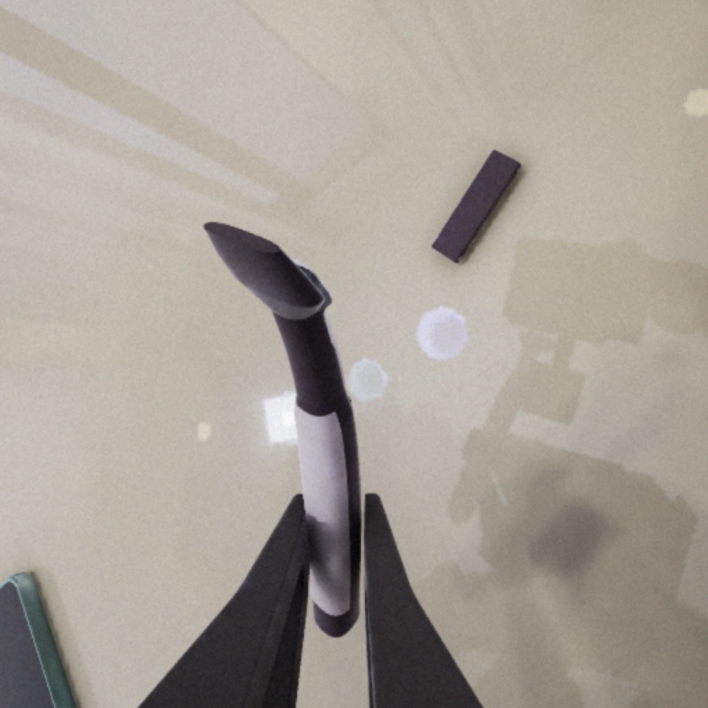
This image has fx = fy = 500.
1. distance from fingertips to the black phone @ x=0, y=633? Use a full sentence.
Measured from the fingertips, the black phone is 0.286 m away.
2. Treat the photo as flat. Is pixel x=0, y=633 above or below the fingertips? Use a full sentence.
Pixel x=0, y=633 appears below the fingertips in the photo.
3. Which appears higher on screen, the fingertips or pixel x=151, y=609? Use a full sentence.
The fingertips are higher in the camera image.
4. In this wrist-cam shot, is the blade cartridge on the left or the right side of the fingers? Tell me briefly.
The blade cartridge is positioned to the gripper's right.
